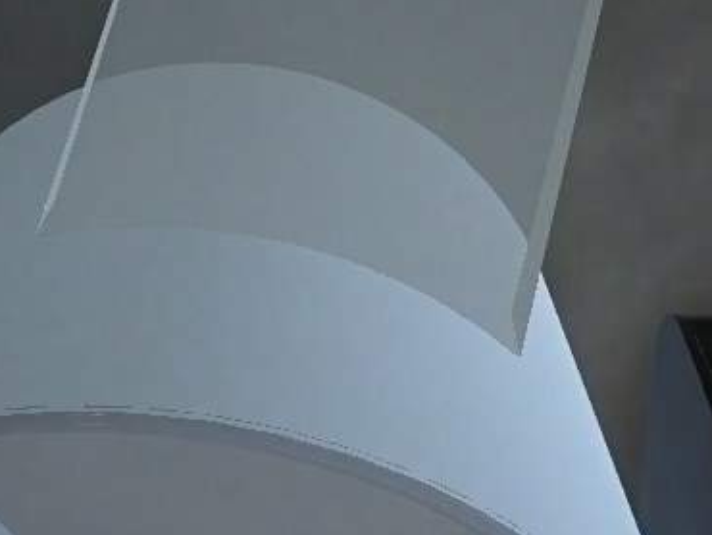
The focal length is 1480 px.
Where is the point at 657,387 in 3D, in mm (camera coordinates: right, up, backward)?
(14, -5, -67)

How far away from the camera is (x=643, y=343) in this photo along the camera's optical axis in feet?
0.358

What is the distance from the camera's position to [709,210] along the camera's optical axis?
10.4 cm

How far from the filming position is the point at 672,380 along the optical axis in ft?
0.208

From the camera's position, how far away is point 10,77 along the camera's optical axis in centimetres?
10.1

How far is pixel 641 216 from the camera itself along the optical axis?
0.105m

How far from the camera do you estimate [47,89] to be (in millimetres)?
101

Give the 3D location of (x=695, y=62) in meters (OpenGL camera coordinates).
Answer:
(0.023, 0.014, -0.100)

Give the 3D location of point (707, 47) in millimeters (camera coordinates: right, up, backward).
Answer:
(23, 15, -99)

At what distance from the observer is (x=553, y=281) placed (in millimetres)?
107

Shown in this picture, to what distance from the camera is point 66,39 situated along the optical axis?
100 mm

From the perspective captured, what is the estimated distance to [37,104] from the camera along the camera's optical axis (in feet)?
0.334
